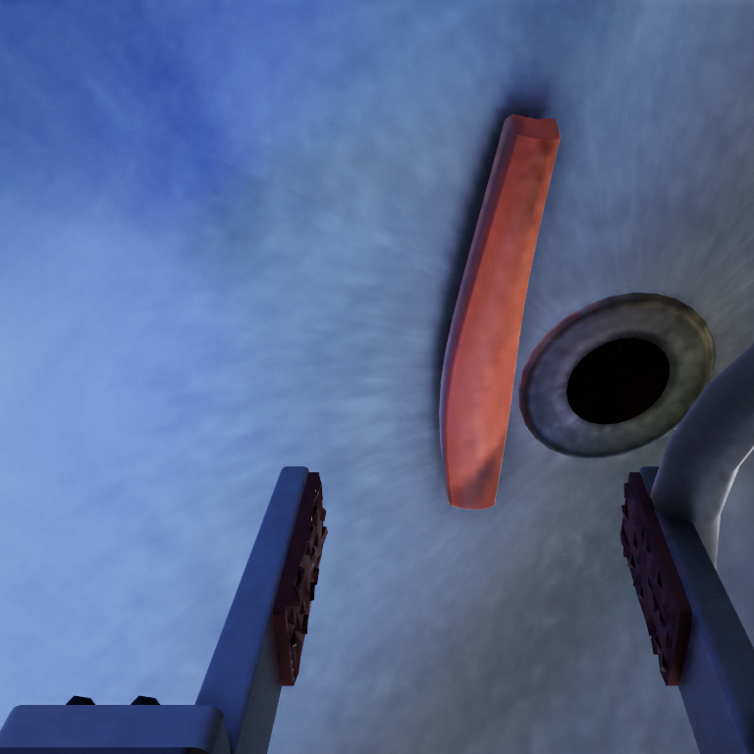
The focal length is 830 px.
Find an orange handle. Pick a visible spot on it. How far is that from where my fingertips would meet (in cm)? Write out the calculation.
Where the fingertips would meet: at (473, 504), depth ≈ 16.8 cm
Orange handle: at (511, 209), depth ≈ 19.8 cm
Ahead = object depth - fingertip depth = 19.8 - 16.8 = 3.0 cm
Right of the fingertips ≈ 1.0 cm
Down from the fingertips ≈ -6.6 cm
Straight-line distance = √(ahead² + right² + down²) = √(3.0² + 1.0² + (-6.6)²) = 7.3 cm
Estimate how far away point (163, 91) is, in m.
0.154
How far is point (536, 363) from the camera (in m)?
0.249
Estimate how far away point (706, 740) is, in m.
0.122
